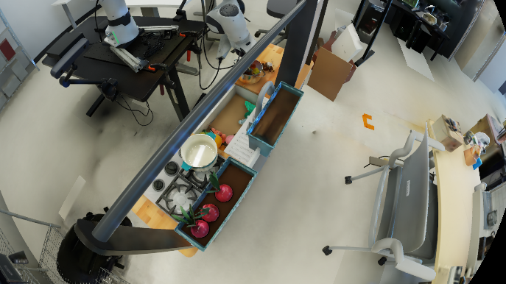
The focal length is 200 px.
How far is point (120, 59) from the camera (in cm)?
87.3
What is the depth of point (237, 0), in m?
0.698
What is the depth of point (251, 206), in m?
1.164
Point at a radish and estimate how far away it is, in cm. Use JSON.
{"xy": [199, 232], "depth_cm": 44.9}
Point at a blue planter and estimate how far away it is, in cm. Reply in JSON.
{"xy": [270, 118], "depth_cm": 66.1}
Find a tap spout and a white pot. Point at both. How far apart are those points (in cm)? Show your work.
Tap spout: pixel (266, 87), depth ≈ 64.2 cm
White pot: pixel (196, 151), depth ≈ 71.6 cm
Offset in the image plane ≈ 33.0 cm
Depth offset = 71.6 − 64.2 = 7.4 cm
Total distance = √(offset in the image plane² + depth offset²) = √(33.0² + 7.4²) = 33.8 cm
